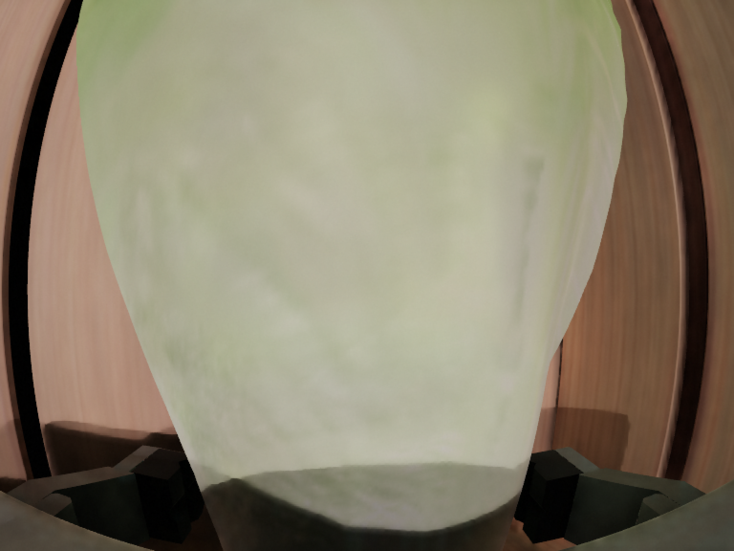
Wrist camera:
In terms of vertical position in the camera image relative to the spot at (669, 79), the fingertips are further down.
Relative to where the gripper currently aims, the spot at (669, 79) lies 12.1 cm to the right and 12.8 cm up.
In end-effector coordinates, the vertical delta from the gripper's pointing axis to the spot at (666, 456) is 1.6 cm down.
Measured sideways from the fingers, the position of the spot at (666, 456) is 11.6 cm to the right.
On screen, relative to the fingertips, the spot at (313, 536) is lower.
